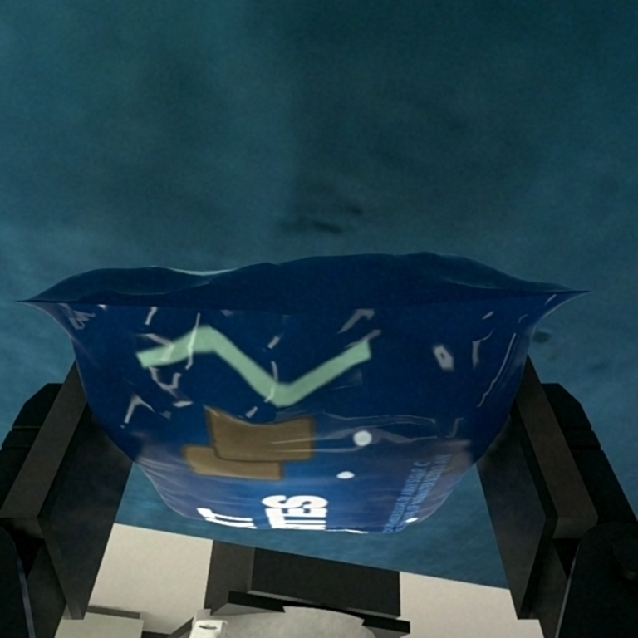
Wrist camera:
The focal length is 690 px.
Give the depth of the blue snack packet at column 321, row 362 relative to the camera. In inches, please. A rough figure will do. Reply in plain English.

The distance from the camera to the blue snack packet at column 321, row 362 is 3 in.

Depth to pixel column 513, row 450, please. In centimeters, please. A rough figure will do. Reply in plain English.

Pixel column 513, row 450 appears at a camera distance of 10 cm.

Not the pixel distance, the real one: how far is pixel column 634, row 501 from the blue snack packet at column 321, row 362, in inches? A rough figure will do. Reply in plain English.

Taking depth into account, pixel column 634, row 501 and the blue snack packet at column 321, row 362 are 14 in apart.

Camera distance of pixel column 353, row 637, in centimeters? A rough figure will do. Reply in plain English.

The range from the camera to pixel column 353, row 637 is 58 cm.

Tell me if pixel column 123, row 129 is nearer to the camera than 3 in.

Nope

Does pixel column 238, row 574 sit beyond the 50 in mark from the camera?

Nope

